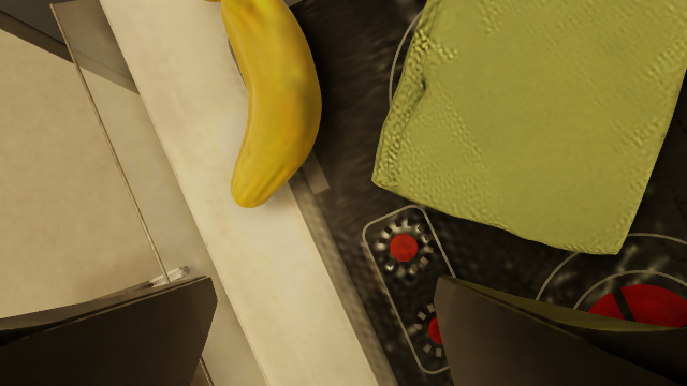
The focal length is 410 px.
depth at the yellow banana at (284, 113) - 152 mm
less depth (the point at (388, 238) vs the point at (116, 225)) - The point at (388, 238)
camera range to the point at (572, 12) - 166 mm
